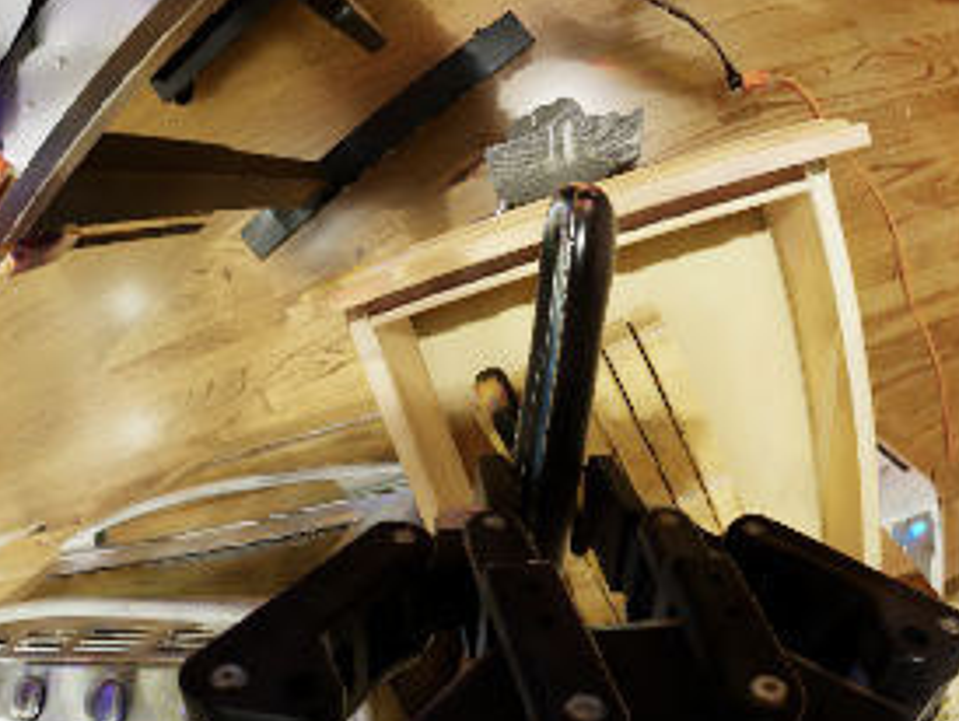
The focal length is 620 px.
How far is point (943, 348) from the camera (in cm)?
102.6
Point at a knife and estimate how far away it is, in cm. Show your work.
Position in the image: (554, 439)
Opposite edges: (525, 373), (594, 382)
Apparent size = sqrt((594 - 525)^2 + (382 - 373)^2) = 70 px
True size: about 1.7 cm
Distance from the camera = focal length * true size / apparent size = 620 * 1.7 / 70 = 15.1 cm
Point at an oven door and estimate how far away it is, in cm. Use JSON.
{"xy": [246, 481], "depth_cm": 75.4}
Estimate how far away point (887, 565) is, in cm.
37.1
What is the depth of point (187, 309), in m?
1.330
